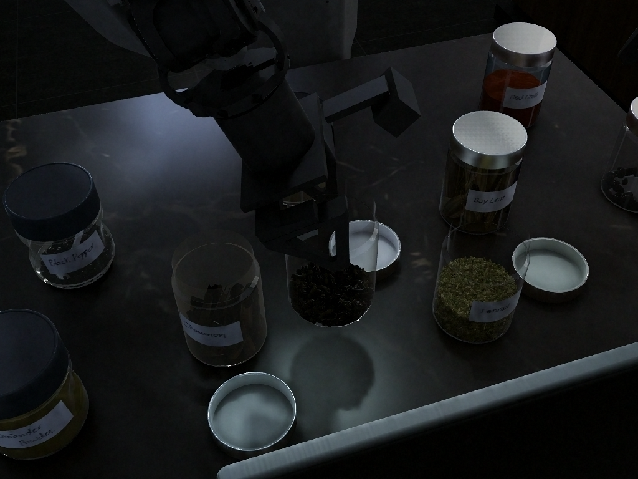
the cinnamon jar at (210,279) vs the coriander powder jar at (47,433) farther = cinnamon jar
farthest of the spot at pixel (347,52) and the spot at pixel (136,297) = spot at pixel (347,52)
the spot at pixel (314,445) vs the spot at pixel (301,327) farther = spot at pixel (301,327)
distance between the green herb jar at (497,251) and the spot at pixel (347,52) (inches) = 21.0
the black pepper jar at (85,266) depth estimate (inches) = 27.3
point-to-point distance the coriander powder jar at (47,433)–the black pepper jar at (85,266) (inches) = 7.5
